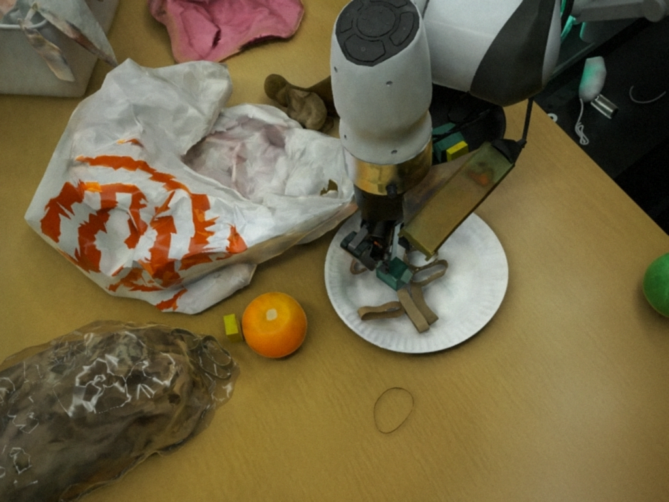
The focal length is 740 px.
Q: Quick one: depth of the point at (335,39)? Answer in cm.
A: 60.3cm
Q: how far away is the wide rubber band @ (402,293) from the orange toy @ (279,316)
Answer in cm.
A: 15.2cm
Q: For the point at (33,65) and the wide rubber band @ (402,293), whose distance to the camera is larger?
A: the point at (33,65)
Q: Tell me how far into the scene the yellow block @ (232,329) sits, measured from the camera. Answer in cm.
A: 88.4cm
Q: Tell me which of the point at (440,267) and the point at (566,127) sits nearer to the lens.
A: the point at (440,267)
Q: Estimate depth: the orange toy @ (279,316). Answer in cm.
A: 85.4cm
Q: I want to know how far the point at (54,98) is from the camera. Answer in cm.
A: 114.8cm
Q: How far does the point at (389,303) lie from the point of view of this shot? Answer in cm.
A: 89.7cm
